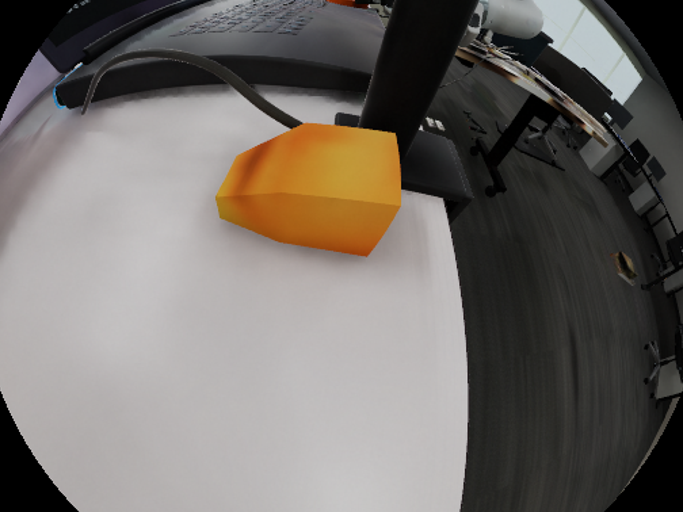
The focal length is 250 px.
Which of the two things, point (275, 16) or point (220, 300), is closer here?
point (220, 300)

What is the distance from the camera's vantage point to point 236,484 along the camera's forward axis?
4.6cm

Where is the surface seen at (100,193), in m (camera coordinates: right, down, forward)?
(-0.112, -0.029, 0.077)

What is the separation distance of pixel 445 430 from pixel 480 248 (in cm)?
121.6

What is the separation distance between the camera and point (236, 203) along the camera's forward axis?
71mm

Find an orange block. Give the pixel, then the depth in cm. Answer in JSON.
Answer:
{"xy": [321, 186], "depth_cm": 6.2}

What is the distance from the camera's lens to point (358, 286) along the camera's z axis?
8.0 cm

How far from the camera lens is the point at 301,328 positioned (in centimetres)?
7.1

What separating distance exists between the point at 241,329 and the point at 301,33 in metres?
0.201

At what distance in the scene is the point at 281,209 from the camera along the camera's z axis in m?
0.066

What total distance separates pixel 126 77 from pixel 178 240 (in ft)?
0.475

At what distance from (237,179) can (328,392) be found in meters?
0.069

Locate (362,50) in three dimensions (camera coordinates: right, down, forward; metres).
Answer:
(0.015, -0.143, 0.135)

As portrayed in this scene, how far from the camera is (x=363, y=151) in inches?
2.75

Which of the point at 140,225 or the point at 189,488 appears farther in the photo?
the point at 140,225

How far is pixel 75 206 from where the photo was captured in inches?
2.79

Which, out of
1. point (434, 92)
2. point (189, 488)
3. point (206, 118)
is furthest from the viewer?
point (206, 118)

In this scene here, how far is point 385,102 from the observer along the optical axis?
0.077 meters
